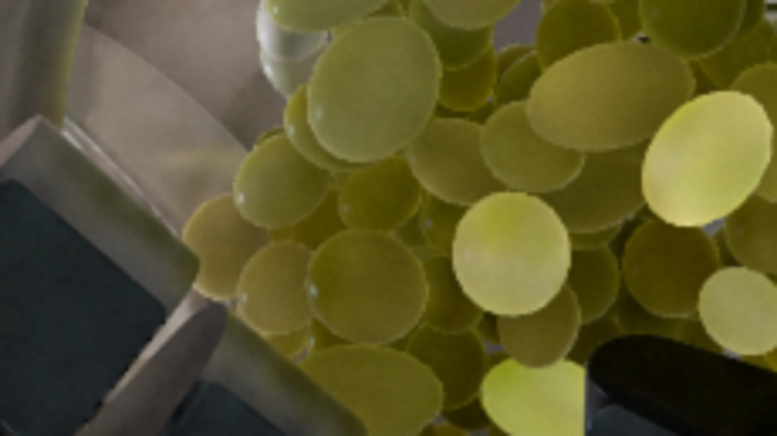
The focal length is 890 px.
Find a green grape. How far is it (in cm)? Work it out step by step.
Position in the image: (521, 241)
Edges: (511, 193), (511, 314)
Apparent span = 314 - 193 = 121 px
Actual span ~ 1.9 cm
Depth = focal length * actual span / apparent span = 890 * 1.9 / 121 = 14.0 cm
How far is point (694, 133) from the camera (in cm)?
11.6
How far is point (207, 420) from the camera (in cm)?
9.4
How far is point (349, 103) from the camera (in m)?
0.136
